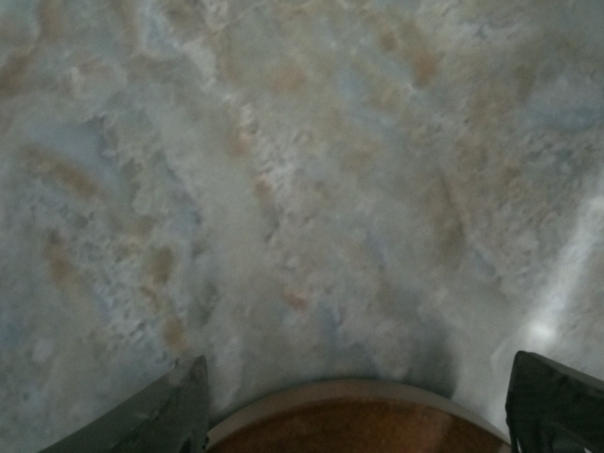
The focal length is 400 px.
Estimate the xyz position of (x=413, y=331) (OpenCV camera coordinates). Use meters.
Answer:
(0.027, 0.025, 0.097)

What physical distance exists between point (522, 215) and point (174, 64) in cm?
9.2

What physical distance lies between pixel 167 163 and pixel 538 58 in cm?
9.4

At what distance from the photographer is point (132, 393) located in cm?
9.6

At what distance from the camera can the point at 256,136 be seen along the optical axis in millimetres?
98

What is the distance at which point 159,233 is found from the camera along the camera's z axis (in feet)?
0.318

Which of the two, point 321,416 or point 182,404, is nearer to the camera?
point 182,404

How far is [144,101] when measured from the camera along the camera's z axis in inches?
3.86

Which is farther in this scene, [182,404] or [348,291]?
[348,291]

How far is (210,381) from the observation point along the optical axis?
0.096 m

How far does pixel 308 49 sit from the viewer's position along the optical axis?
99mm

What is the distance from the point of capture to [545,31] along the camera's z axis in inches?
3.90

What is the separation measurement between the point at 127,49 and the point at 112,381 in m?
0.080

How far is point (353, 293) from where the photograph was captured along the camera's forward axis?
9.7 centimetres

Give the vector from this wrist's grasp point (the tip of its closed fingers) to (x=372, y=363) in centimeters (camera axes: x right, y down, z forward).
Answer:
(0.5, 0.1, 1.4)

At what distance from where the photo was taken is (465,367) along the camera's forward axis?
9.6 cm

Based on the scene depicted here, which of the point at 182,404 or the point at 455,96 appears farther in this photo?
the point at 455,96

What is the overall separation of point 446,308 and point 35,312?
0.098 metres

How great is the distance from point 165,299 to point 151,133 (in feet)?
0.132

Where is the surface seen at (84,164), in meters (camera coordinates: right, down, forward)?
(-0.052, -0.015, 0.097)

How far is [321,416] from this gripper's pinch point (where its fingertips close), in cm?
1.1

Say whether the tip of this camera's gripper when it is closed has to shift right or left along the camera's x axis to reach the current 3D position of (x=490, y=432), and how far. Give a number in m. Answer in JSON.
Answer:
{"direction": "right", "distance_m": 0.027}

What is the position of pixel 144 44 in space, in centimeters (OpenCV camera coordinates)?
(-3.8, -4.4, 9.8)
